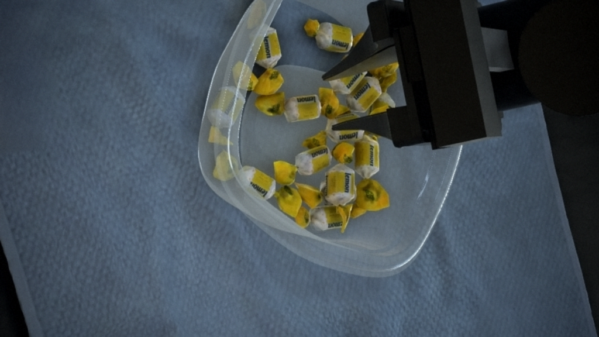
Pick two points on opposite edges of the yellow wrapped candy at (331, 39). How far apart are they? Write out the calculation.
True size ≈ 1.6 cm
Edge pixels: (329, 50), (335, 24)
Size in pixels = √((335 − 329)² + (50 − 24)²) = 27 px
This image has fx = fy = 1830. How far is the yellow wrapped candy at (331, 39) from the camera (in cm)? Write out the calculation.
Depth = focal length × true size / size in pixels = 1830 × 1.6 / 27 = 108.4 cm
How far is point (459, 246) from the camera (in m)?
1.169
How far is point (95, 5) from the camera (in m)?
1.005
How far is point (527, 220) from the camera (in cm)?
120.9
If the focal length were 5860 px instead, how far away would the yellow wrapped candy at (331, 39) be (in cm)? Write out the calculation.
Depth = focal length × true size / size in pixels = 5860 × 1.6 / 27 = 347.3 cm
